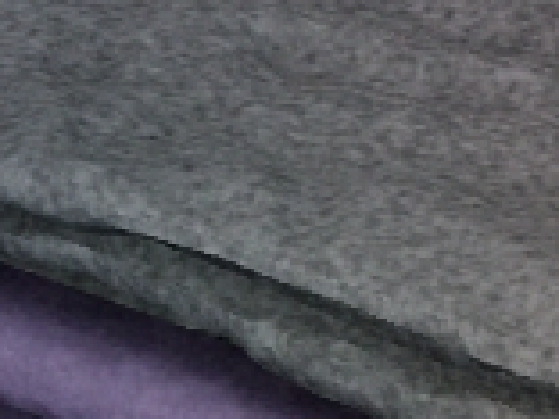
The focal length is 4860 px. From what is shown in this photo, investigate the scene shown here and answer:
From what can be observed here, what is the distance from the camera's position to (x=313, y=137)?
2.001 ft

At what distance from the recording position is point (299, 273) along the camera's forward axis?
0.581 metres

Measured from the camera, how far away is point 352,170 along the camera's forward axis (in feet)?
1.973

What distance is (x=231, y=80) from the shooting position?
0.622 metres

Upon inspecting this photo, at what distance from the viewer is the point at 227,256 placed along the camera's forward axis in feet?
1.922

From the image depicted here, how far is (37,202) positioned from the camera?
0.595 meters

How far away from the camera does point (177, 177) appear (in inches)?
23.48

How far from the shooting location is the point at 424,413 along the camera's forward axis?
0.572 meters

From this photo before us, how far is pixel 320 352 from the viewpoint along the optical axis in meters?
0.577
